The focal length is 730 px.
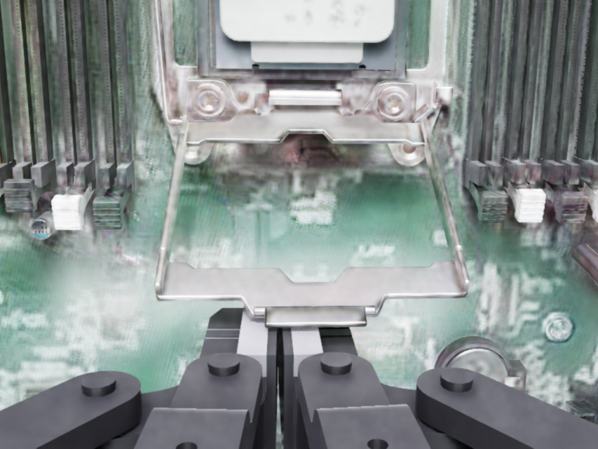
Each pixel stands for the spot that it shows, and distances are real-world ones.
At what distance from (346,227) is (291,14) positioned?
5.8cm

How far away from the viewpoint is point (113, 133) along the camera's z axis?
0.19m

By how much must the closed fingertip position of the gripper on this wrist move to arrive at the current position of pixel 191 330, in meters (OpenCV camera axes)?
(-0.026, 0.005, 0.052)

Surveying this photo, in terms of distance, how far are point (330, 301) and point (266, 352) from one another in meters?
0.02

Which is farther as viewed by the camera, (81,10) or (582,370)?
(582,370)

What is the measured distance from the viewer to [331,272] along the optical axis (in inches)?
8.01

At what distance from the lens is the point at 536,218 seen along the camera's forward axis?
0.598ft

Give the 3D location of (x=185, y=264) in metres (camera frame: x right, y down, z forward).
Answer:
(-0.022, 0.008, 0.144)

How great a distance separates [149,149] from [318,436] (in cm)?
11.8

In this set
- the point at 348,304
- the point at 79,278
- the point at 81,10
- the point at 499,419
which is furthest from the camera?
the point at 79,278

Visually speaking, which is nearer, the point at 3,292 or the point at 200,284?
the point at 200,284

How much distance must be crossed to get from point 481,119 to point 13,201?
4.69 inches

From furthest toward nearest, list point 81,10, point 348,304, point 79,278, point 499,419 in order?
point 79,278 → point 81,10 → point 348,304 → point 499,419

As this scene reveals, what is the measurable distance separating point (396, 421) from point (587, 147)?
12.8 cm

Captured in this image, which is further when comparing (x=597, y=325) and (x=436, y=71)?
(x=597, y=325)

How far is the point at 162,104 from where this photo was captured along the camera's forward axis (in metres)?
0.18

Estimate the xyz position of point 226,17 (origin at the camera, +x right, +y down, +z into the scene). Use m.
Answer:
(-0.017, -0.050, 0.177)

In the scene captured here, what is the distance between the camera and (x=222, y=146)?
19.4cm

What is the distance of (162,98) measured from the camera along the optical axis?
183 mm

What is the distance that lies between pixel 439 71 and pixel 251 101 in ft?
0.16

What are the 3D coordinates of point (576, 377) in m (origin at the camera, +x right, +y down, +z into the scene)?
(0.082, 0.045, 0.214)

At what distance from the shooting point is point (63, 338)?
0.21m

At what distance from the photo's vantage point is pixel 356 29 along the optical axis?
0.18m

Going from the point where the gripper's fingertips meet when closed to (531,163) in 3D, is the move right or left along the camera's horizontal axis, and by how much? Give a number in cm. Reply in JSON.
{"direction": "right", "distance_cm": 6.4}

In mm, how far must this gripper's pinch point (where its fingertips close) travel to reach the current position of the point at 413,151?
69

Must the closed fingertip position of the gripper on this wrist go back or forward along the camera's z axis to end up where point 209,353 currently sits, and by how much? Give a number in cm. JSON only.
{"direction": "back", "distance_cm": 2.2}

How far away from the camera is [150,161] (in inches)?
7.65
